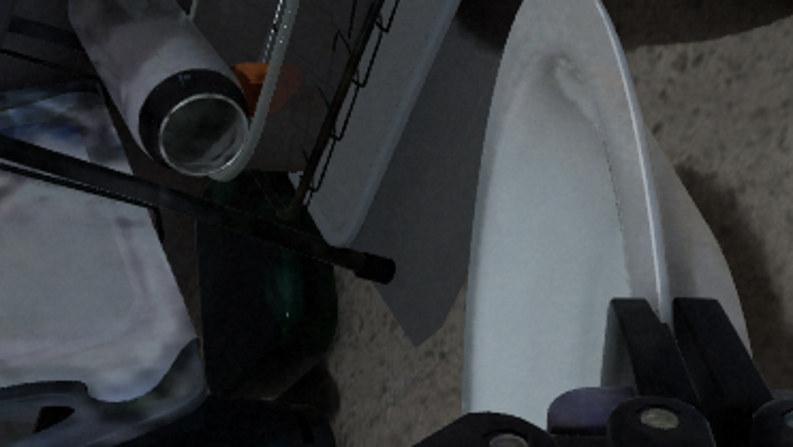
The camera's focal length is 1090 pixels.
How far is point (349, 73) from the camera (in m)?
0.623
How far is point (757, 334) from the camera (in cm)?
46.2
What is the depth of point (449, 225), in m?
0.661
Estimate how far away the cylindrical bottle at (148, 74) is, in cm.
68.7
